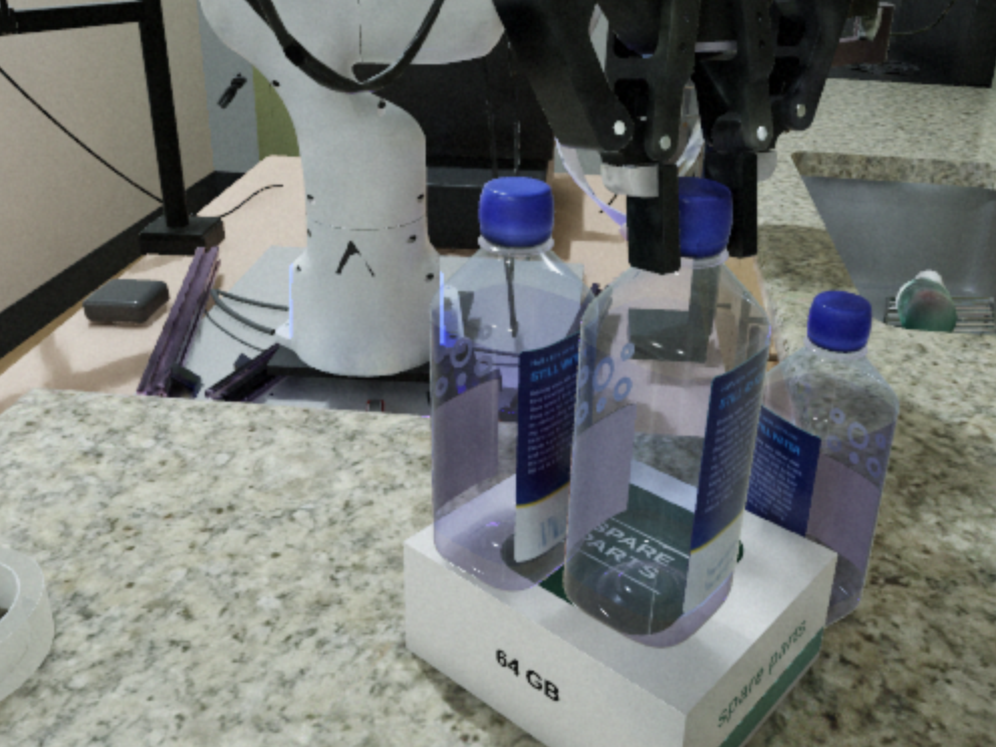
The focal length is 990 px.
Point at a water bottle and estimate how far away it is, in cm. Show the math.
Pixel: (663, 420)
Endpoints: (572, 439), (752, 453)
Span in pixels = sqrt((752 - 572)^2 + (453 - 439)^2) = 181 px
Real span: about 6.9 cm
Distance = focal length * real span / span in pixels = 990 * 6.9 / 181 = 37.7 cm
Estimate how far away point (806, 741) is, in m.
0.458
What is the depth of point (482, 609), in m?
0.447
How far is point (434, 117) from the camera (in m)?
1.355
